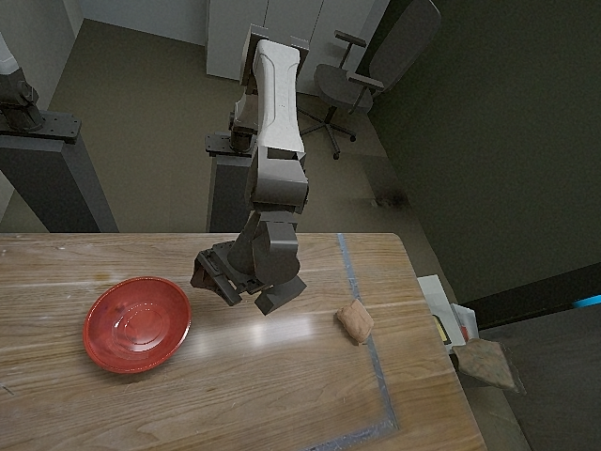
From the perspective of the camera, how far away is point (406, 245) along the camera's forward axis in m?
2.096

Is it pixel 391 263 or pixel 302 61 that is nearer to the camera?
pixel 302 61

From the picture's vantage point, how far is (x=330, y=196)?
6.923 feet

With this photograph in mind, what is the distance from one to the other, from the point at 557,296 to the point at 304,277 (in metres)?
1.523

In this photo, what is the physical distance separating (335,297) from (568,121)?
1611mm

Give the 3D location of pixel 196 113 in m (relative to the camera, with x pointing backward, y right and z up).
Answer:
(-2.124, -0.802, 0.868)

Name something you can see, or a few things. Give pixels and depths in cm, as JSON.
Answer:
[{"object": "red bowl", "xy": [160, 324], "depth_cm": 53.0}]

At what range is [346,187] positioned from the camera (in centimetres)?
222.6

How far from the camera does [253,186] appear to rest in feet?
1.182

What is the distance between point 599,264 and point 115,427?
1883 mm

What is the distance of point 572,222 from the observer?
1382mm

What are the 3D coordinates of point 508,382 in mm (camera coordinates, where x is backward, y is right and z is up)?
(-1263, 956, -723)

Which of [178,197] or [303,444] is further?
[178,197]

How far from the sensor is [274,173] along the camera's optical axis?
350 mm

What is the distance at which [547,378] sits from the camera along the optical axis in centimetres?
148.2

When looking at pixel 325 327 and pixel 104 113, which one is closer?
pixel 325 327

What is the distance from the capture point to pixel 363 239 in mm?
821

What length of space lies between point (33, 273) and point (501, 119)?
2218 mm
